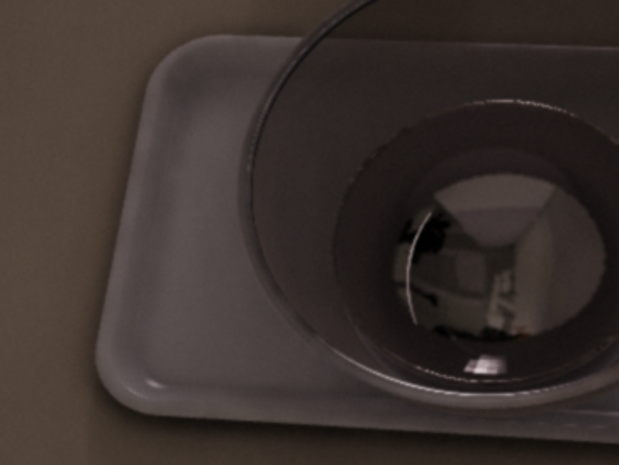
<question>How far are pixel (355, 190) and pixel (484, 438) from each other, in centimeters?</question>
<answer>Roughly 11.8 cm</answer>
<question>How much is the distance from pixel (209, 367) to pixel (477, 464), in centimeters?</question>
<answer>Roughly 12.6 cm</answer>
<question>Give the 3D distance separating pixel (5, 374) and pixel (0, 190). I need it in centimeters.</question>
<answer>Roughly 9.6 cm</answer>
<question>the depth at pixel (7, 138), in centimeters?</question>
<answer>Roughly 127.4 cm</answer>
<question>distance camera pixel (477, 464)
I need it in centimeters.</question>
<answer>Roughly 115.6 cm</answer>
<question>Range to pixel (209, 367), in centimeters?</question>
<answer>Roughly 119.4 cm</answer>
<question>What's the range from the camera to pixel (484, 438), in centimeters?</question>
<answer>Roughly 116.1 cm</answer>
